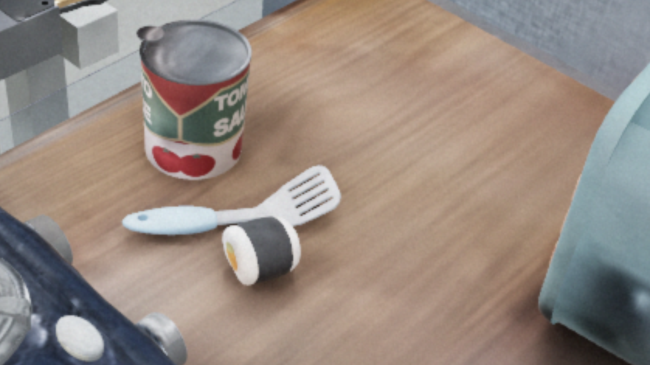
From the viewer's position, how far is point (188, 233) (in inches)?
21.79

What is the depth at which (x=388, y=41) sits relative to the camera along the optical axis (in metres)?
0.72

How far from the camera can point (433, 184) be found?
613 millimetres

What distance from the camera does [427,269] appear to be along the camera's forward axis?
1.833ft

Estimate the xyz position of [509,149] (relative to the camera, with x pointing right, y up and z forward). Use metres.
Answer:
(0.116, 0.021, 0.644)

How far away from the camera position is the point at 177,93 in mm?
550

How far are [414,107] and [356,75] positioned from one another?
5.0 centimetres

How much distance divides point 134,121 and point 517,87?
26.1 cm

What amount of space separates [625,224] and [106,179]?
29.4 cm

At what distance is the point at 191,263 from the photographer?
544mm

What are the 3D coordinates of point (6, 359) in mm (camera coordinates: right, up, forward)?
(-138, -77, 431)

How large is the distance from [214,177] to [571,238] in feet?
0.72

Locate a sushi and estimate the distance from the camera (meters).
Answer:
[262,247], 0.515 meters

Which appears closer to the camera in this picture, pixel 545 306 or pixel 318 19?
pixel 545 306

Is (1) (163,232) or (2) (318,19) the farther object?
(2) (318,19)

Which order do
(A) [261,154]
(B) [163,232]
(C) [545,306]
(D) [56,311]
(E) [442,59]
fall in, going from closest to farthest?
1. (D) [56,311]
2. (C) [545,306]
3. (B) [163,232]
4. (A) [261,154]
5. (E) [442,59]

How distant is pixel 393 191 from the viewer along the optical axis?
0.60m

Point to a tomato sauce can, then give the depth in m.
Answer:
[208, 125], 0.567 m

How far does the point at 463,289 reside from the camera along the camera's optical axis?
0.55 meters
